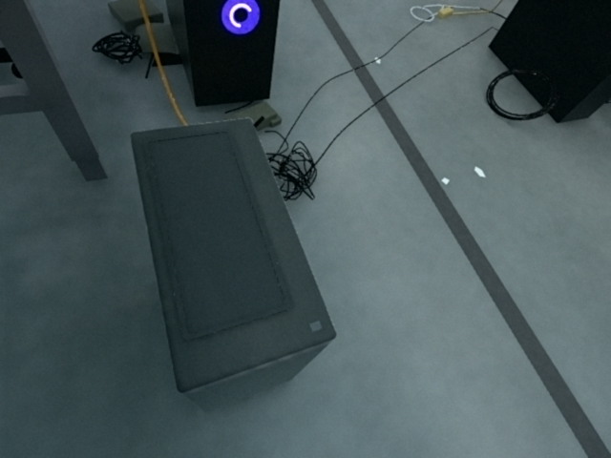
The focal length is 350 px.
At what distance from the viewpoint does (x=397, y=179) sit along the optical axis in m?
1.308

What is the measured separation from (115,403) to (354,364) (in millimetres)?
586

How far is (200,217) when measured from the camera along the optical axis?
54.9 centimetres

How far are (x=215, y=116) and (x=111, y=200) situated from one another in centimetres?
48.2

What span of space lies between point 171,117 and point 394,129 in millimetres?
866

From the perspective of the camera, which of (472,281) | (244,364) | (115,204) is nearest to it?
(244,364)

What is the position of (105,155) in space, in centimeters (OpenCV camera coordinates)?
(-64.6, -23.9, 114.0)

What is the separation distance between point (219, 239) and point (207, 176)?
0.119 m

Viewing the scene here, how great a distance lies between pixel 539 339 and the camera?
1080 millimetres

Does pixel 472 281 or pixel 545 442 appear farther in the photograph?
pixel 472 281

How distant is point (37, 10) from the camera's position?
1.426 metres

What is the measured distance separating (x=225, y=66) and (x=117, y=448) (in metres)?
1.106

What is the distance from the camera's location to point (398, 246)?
1.160 meters

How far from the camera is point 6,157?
107.2 cm

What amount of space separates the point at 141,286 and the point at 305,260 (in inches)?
23.98

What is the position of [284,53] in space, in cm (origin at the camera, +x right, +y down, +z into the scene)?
(-9.5, -77.8, 156.7)

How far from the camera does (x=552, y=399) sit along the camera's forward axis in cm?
99.3

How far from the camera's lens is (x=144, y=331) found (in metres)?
0.896

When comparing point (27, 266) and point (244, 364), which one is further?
point (27, 266)

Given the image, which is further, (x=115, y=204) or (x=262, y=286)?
(x=115, y=204)

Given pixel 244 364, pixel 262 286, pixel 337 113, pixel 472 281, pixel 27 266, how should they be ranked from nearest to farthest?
pixel 244 364, pixel 262 286, pixel 27 266, pixel 472 281, pixel 337 113

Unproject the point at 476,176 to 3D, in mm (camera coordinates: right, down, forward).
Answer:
(676, -209, 1392)

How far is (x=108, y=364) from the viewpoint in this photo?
845 mm
